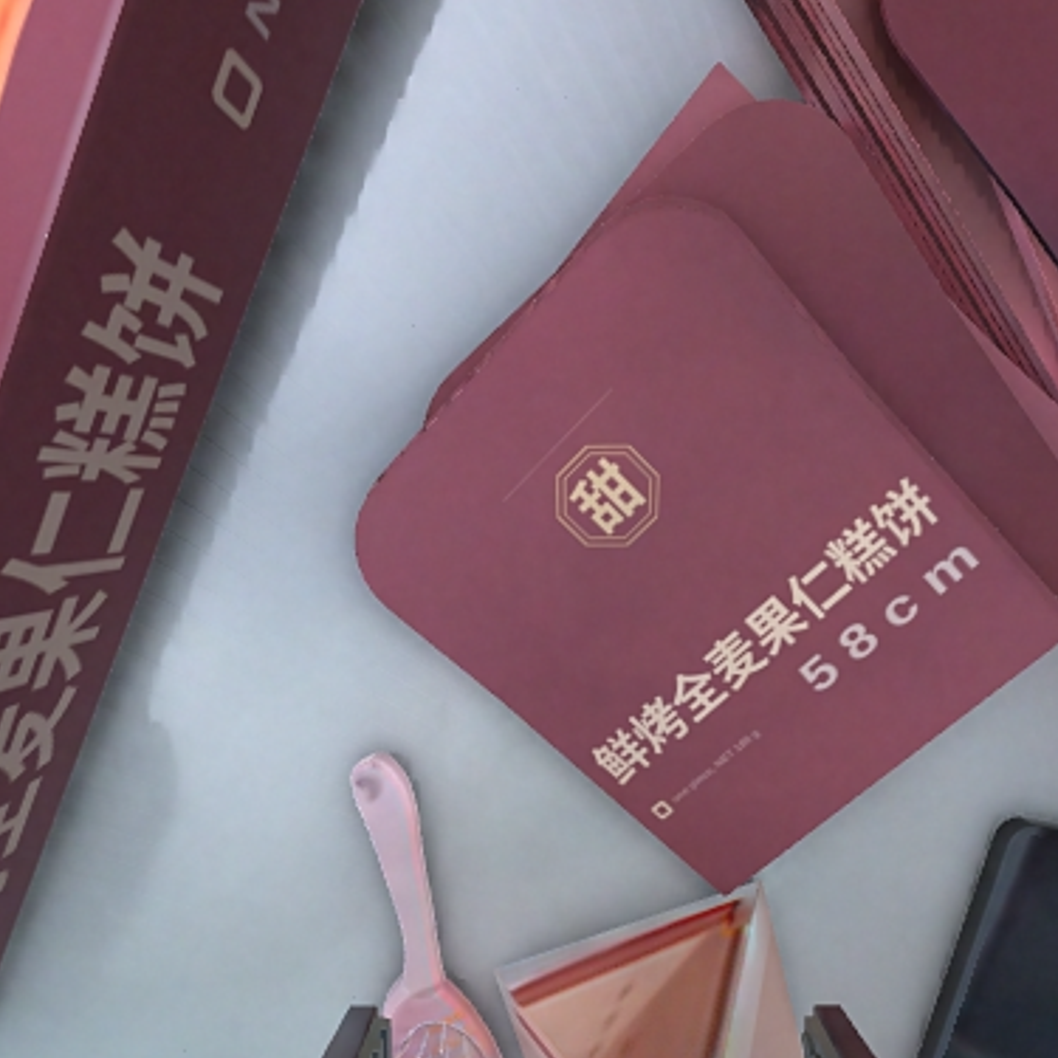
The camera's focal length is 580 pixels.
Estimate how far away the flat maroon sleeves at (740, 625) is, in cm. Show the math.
True span: about 19.8 cm
Endpoints: (497, 341), (874, 781)
Span in pixels = sqrt((874 - 497)^2 + (781 - 341)^2) = 579 px
Distance from the camera = focal length * true span / span in pixels = 580 * 19.8 / 579 = 19.8 cm
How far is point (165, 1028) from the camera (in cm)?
21.7
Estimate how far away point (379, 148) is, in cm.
18.6
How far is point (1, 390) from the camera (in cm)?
11.9
